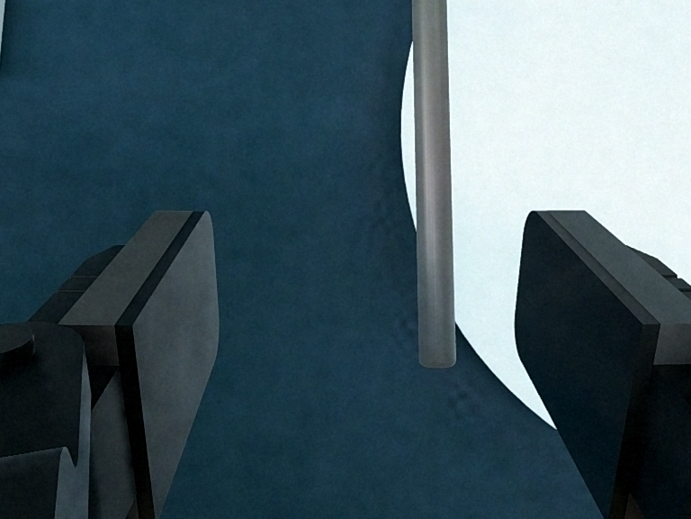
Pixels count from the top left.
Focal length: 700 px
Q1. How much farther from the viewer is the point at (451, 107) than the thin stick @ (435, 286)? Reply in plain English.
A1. Estimated 0.092 m.

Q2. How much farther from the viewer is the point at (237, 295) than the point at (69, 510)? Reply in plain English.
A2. Estimated 0.178 m.

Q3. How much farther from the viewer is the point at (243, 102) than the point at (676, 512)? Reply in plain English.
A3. Estimated 0.155 m.

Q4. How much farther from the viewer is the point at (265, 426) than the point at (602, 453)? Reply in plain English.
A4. Estimated 0.142 m.

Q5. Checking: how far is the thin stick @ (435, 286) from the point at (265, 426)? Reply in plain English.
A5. About 0.119 m apart.

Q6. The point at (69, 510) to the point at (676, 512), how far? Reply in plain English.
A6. About 0.049 m.

